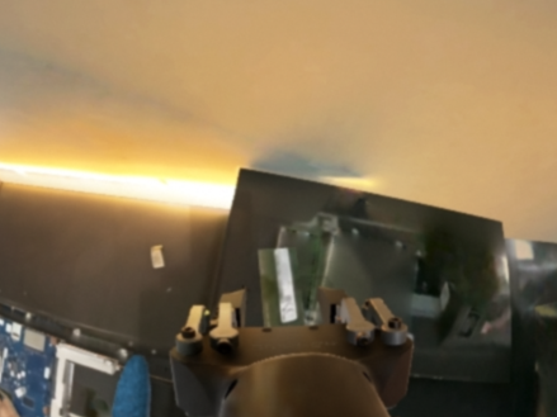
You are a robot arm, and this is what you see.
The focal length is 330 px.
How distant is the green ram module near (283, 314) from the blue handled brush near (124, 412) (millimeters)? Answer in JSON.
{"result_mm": 148}
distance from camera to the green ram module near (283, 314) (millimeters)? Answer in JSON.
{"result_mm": 219}
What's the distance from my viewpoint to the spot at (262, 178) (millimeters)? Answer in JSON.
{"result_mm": 264}
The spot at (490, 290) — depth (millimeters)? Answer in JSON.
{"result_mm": 225}
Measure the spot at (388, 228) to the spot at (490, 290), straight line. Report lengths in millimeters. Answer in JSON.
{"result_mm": 104}
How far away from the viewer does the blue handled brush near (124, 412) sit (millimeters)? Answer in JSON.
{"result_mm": 200}
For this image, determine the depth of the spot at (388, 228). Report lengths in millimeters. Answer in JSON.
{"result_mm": 247}
